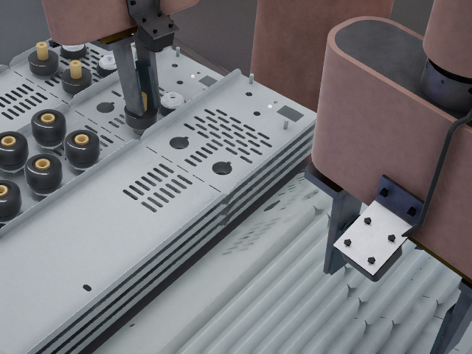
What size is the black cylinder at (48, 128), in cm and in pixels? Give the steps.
Actual size ≈ 3.6 cm
Edges: (48, 109), (48, 148)
Size in pixels = 148 - 109 = 39 px
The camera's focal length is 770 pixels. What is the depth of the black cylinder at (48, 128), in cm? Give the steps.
Depth = focal length × actual size / size in pixels = 770 × 3.6 / 39 = 71.1 cm
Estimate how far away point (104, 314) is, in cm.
57.9
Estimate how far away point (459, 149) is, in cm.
35.7
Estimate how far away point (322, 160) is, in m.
0.44
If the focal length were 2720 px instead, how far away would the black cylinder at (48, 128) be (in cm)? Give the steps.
Depth = focal length × actual size / size in pixels = 2720 × 3.6 / 39 = 251.1 cm
